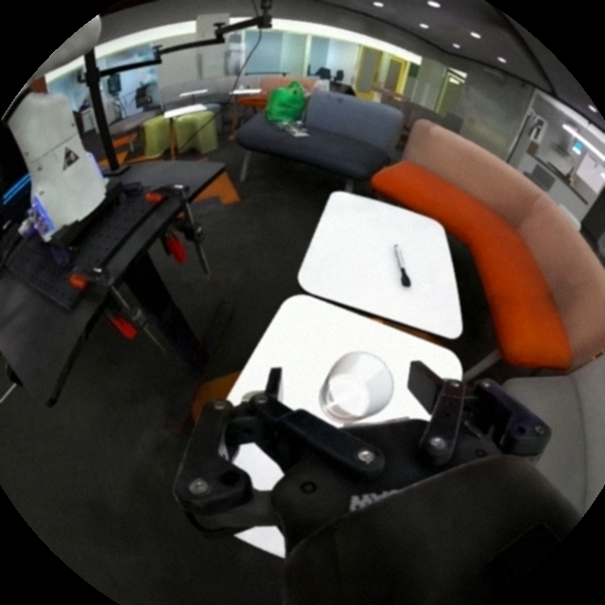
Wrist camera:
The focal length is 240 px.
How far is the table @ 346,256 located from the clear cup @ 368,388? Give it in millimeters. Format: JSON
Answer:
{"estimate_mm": 281}
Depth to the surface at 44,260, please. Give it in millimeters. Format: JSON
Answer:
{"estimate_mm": 276}
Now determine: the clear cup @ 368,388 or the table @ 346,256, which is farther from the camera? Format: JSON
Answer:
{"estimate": "table"}
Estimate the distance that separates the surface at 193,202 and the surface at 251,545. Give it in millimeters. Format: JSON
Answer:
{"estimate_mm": 2075}
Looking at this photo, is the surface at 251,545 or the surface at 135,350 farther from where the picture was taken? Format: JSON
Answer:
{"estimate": "surface at 135,350"}
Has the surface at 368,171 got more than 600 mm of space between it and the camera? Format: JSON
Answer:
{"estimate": true}
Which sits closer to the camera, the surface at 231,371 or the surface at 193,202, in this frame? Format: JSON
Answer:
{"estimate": "surface at 231,371"}
